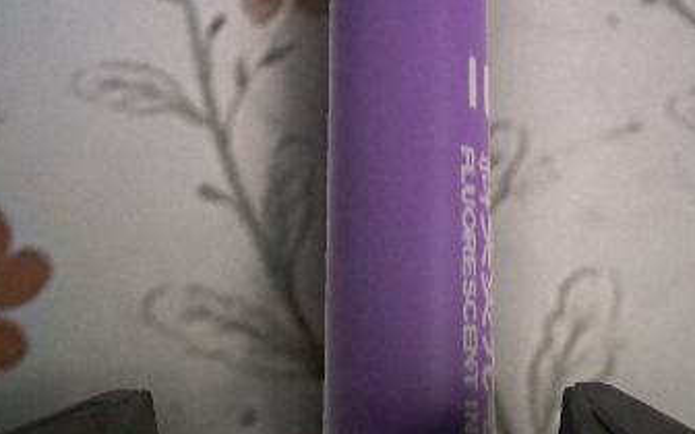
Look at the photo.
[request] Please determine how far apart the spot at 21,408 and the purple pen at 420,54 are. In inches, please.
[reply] 2.0
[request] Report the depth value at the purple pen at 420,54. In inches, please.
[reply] 3.0
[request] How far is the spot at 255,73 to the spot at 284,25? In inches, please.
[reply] 0.2
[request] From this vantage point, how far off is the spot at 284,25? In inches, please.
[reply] 3.7
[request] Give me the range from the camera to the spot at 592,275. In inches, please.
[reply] 3.4
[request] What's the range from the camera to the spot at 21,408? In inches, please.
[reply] 3.5
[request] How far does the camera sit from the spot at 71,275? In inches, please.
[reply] 3.6
